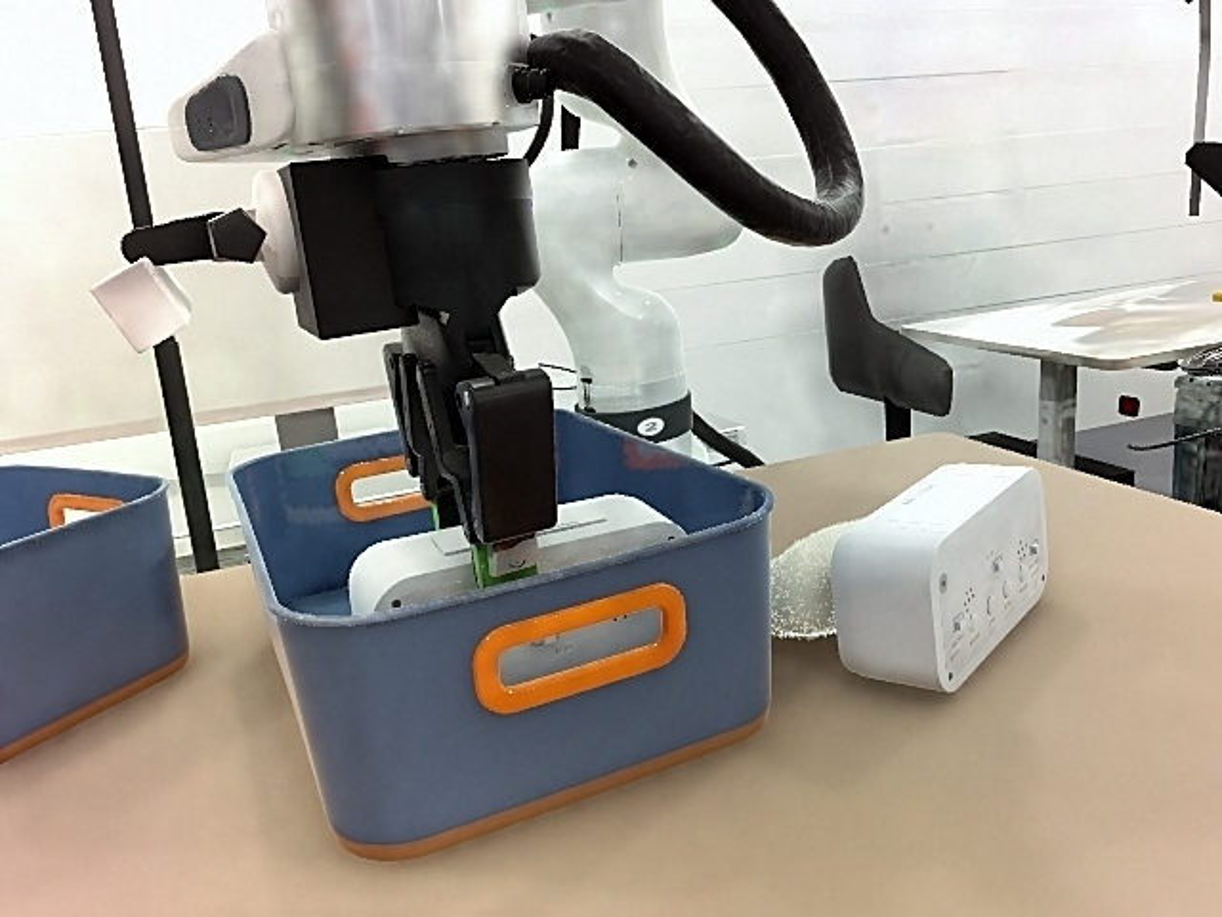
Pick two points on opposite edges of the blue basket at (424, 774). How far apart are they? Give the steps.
Real span ≈ 18.3 cm
Edge pixels: (282, 673), (769, 535)
Span in pixels = sqrt((769 - 282)^2 + (673 - 535)^2) = 506 px
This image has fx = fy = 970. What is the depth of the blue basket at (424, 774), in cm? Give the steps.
Depth = focal length * real span / span in pixels = 970 * 18.3 / 506 = 35.1 cm
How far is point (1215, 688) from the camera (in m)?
0.40
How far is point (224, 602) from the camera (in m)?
0.60
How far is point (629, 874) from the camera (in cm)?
32.4
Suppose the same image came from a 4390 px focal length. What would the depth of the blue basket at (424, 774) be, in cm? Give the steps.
Depth = focal length * real span / span in pixels = 4390 * 18.3 / 506 = 158.8 cm
